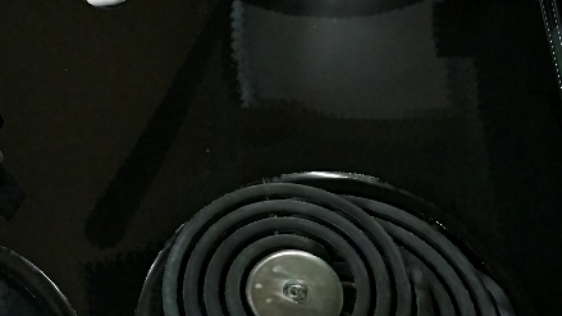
Estimate how far from the lens the burner at x=284, y=280 is. [centimeters] Just the number. Answer: 71
Find the real distance, not the image one, between the burner at x=284, y=280 and point x=56, y=251. [centimeters] Just the number. Answer: 13
Taking depth into account, what's the distance between point x=63, y=224 and point x=231, y=65 in centimeters? Just the number. Answer: 16
Depth reading at point x=231, y=65 in centimeters? Just the number. Answer: 83
If I'm looking through this camera, how far away is point x=56, y=251 in centimeters? Just the number. Answer: 73
How far is point x=370, y=291 from point x=135, y=274 in centimeters? Just the number. Answer: 13
From the camera, how far is point x=370, y=291 in centimeters? Just the number. Answer: 71
Can you tell how far point x=135, y=274 is from the camera in centimeters? Just the number. Answer: 73
